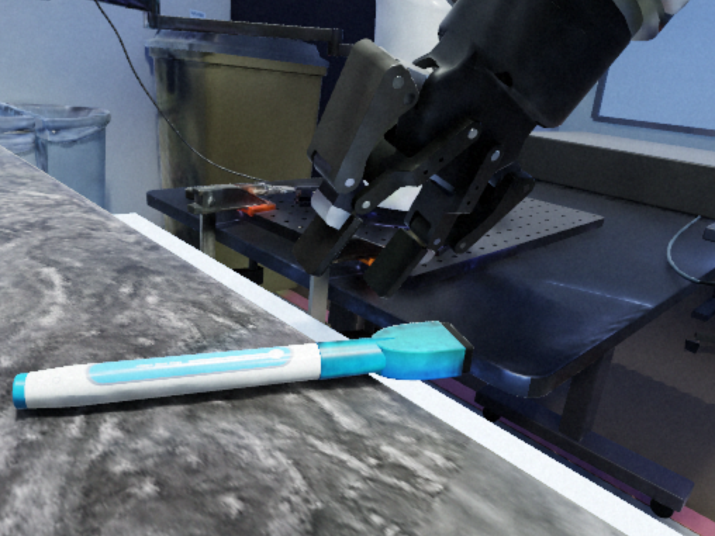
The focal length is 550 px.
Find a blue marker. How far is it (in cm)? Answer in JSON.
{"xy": [161, 381], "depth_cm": 13.7}
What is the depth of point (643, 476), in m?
1.320
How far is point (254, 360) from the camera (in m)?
0.146
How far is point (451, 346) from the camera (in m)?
0.160
